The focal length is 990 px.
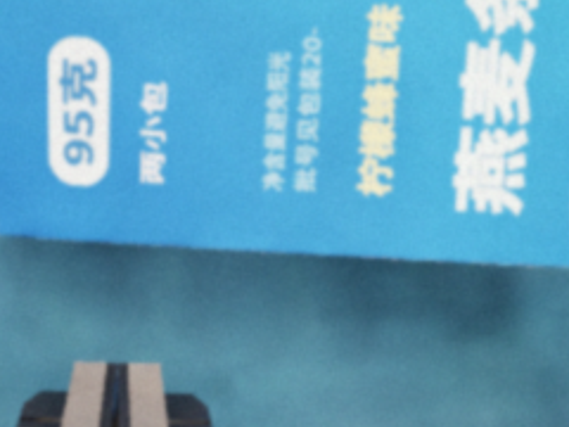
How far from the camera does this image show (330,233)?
0.160 m

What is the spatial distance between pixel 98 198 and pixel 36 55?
0.080 feet

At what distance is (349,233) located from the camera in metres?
0.160

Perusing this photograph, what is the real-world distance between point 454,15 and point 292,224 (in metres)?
0.041

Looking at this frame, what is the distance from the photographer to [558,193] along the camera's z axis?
165 mm

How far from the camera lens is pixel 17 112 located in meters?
0.152

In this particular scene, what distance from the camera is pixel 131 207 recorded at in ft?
0.509

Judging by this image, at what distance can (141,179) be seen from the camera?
15.5cm

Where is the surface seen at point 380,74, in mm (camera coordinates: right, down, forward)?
(15, -22, 159)

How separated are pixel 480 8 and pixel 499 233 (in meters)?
0.036

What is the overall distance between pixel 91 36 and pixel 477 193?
0.066 meters

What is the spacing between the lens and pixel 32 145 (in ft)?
0.500

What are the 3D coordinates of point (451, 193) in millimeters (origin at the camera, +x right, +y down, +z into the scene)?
(26, -3, 162)

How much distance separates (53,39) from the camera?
0.152m

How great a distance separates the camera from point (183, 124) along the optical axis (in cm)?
15.5

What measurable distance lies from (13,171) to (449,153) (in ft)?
0.227

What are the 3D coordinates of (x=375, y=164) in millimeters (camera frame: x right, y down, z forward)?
(14, -8, 160)
